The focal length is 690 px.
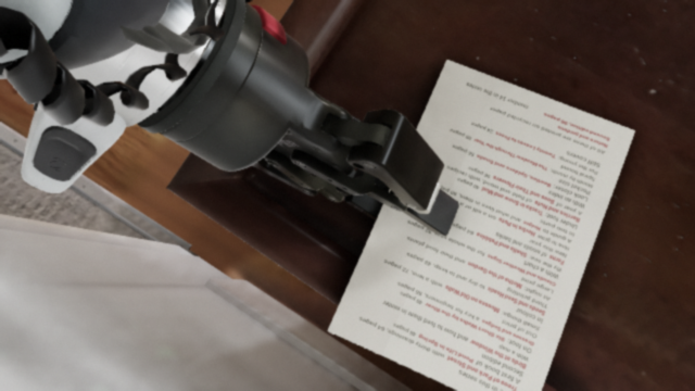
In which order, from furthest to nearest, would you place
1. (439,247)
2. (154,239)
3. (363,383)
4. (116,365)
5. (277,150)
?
(154,239) > (363,383) > (116,365) > (439,247) > (277,150)

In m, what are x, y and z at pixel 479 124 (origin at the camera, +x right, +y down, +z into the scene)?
(0.082, -0.044, 0.430)

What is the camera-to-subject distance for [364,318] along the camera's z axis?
40.1 cm

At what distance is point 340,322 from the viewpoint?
15.77 inches

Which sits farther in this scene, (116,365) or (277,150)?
(116,365)

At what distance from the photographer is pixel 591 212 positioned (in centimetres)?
41.3

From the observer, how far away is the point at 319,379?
79.5 centimetres

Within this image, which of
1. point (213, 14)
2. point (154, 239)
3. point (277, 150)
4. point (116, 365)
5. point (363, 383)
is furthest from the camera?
point (154, 239)

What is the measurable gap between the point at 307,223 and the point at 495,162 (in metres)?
0.125

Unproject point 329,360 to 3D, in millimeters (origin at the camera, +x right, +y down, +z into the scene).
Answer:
(-23, 212, 889)

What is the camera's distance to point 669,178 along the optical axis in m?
0.425

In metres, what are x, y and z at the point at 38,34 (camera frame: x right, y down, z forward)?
(-0.060, -0.031, 0.133)

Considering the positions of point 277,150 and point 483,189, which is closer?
point 277,150

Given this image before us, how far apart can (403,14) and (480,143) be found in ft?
0.341

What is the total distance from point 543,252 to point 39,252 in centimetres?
43.3

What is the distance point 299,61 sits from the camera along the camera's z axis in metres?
0.319

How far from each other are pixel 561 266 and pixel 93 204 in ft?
3.055

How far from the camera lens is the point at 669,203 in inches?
16.66

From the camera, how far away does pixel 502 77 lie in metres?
0.445

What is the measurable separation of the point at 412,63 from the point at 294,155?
146 millimetres

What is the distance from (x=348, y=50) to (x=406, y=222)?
0.413ft

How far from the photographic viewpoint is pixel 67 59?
0.530 feet

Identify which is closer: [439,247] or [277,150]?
[277,150]
